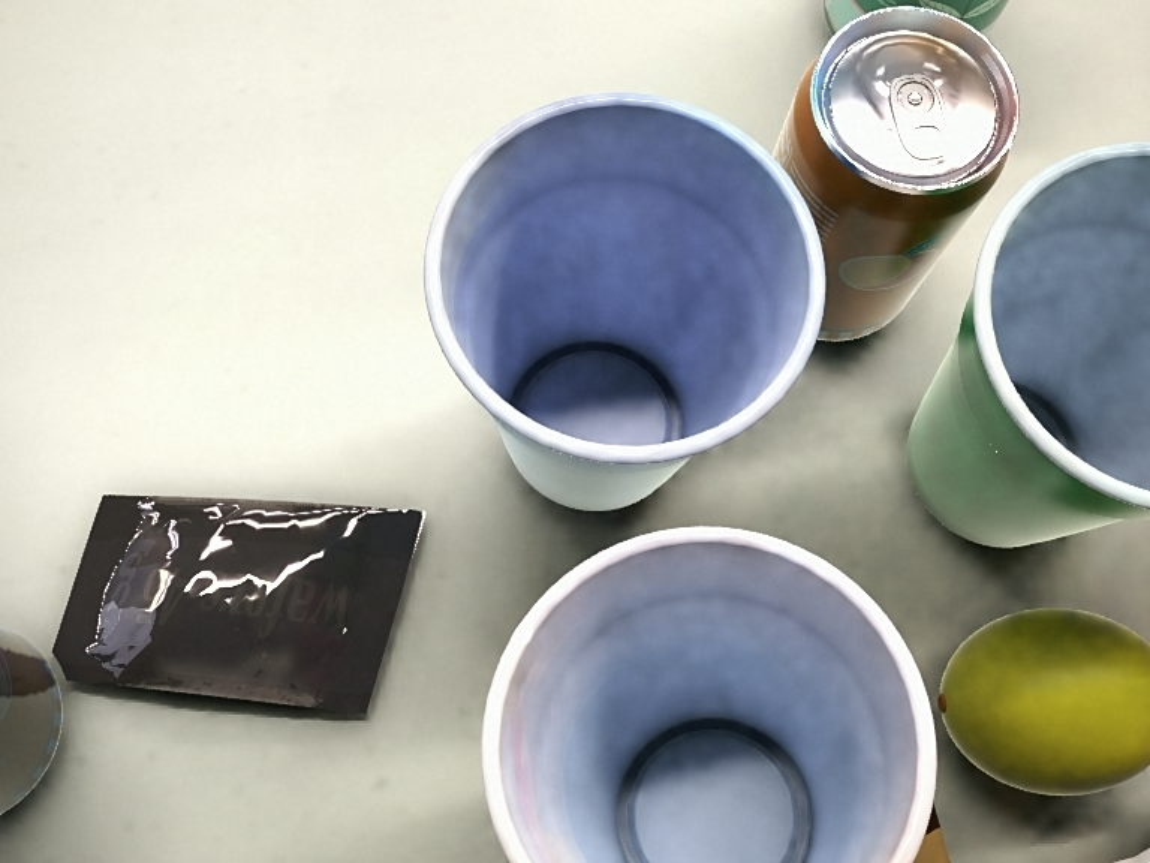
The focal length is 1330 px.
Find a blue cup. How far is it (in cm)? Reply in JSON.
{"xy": [556, 267], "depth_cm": 37.8}
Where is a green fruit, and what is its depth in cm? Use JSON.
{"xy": [1023, 730], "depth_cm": 35.2}
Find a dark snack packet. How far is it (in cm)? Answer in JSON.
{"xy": [244, 616], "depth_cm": 37.9}
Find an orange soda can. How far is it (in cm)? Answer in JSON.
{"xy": [893, 206], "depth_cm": 33.7}
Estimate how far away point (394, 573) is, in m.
0.397
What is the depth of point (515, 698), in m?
0.287
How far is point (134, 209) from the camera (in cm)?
43.3
